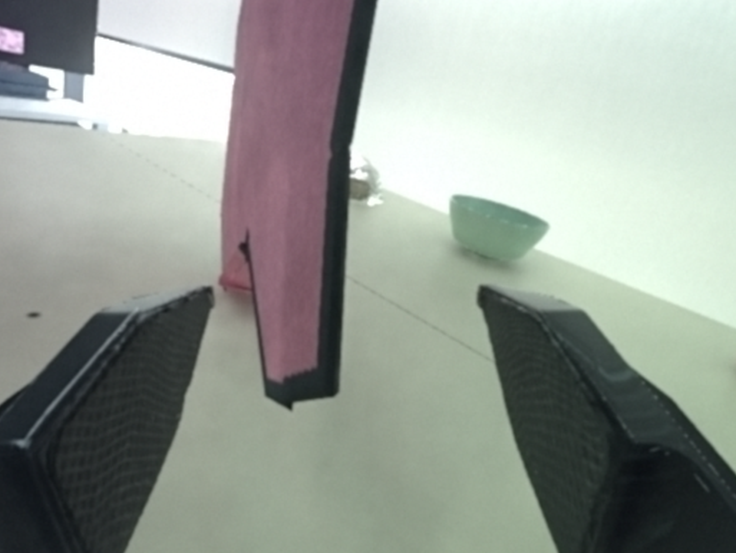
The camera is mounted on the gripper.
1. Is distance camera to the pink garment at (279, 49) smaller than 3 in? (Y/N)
N
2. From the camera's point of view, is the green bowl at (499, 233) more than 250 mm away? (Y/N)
Y
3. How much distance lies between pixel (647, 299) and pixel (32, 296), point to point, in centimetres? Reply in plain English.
Between pixel (647, 299) and pixel (32, 296), the distance is 65.5 cm.
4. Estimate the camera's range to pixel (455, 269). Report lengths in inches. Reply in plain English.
Looking through the camera, pixel (455, 269) is about 19.5 in away.
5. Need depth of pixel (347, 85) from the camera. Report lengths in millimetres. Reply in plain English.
The depth of pixel (347, 85) is 109 mm.
